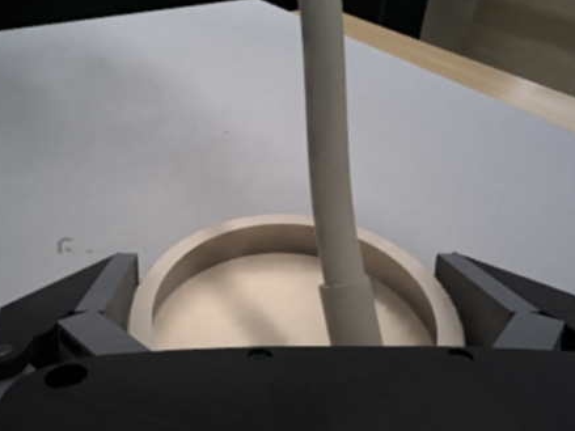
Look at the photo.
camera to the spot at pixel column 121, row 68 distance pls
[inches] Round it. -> Maybe 15 in.
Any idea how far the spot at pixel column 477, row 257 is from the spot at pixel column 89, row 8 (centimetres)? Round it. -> About 137 cm.
